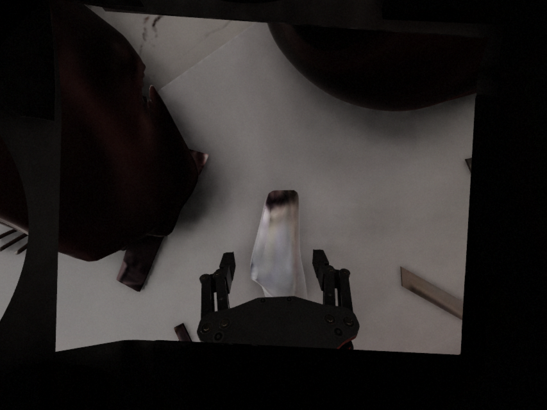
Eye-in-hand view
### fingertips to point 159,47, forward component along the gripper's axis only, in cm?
12.5 cm

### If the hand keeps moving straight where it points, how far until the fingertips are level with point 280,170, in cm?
6.1 cm

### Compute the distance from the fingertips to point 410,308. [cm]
18.5 cm

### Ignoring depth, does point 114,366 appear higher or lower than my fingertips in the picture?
Lower

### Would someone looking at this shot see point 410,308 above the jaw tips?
No

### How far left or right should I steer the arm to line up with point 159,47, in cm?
Left by 12.1 cm

